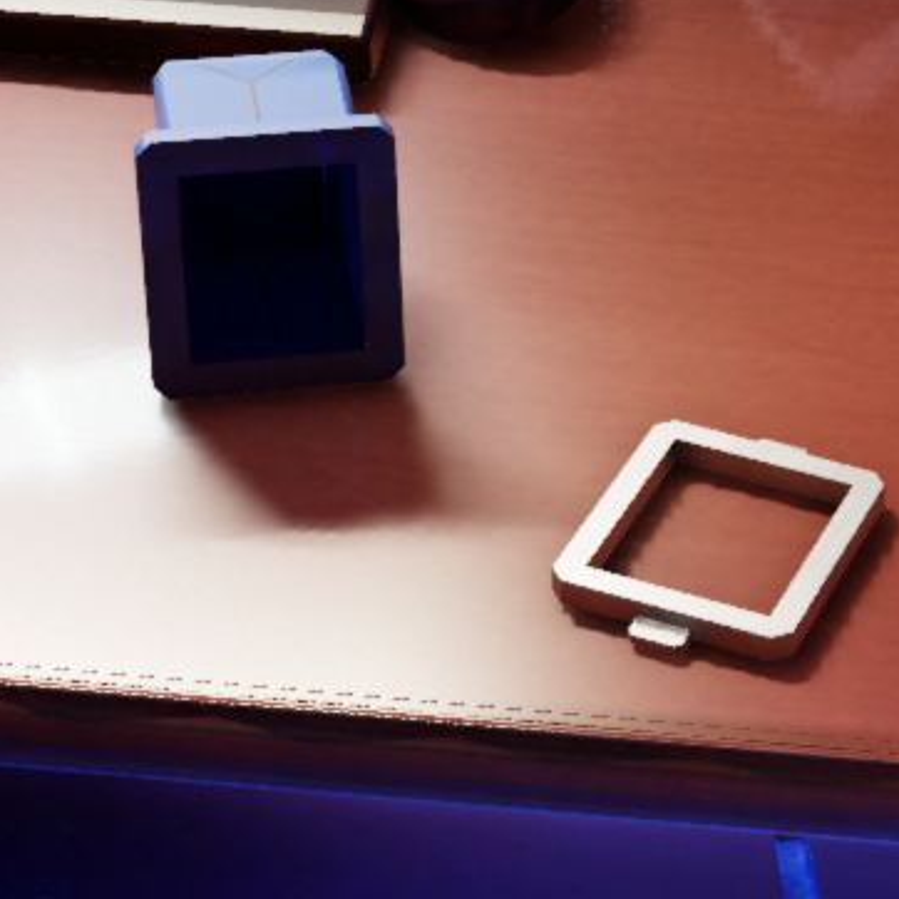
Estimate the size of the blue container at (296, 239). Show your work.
Real size ≈ 8.8 cm
Edge pixels: (257, 54), (283, 389)
Size in the image = √((283 − 257)² + (389 − 54)²) = 336 px
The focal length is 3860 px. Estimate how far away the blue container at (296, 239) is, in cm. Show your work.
Distance = focal length × real size ÷ size in the image = 3860 × 8.8 ÷ 336 = 101.1 cm
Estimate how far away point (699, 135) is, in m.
1.062
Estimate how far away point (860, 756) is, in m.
0.853
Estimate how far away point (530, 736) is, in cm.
85.6
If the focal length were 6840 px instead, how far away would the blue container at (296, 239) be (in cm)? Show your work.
Distance = focal length × real size ÷ size in the image = 6840 × 8.8 ÷ 336 = 179.1 cm
